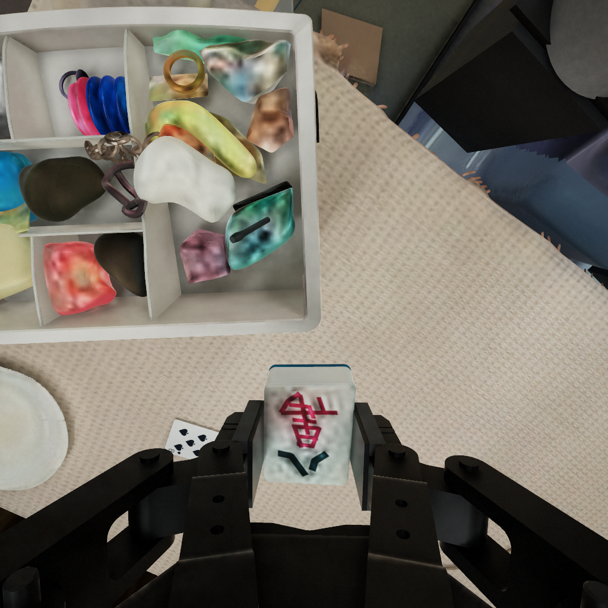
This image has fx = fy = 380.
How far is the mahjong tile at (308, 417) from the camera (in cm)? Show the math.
Real size ~ 4.6 cm
Edge pixels: (307, 483), (310, 363)
Apparent size = sqrt((310 - 307)**2 + (483 - 363)**2) = 120 px
Distance from the camera = focal length * real size / apparent size = 380 * 4.6 / 120 = 14.6 cm
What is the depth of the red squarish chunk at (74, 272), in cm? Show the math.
Real size ~ 3.9 cm
Edge pixels: (65, 242), (87, 309)
Apparent size = sqrt((87 - 65)**2 + (309 - 242)**2) = 71 px
Distance from the camera = focal length * real size / apparent size = 380 * 3.9 / 71 = 20.9 cm
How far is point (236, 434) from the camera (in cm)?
11.9
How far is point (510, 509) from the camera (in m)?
0.084
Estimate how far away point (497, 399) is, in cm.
48.8
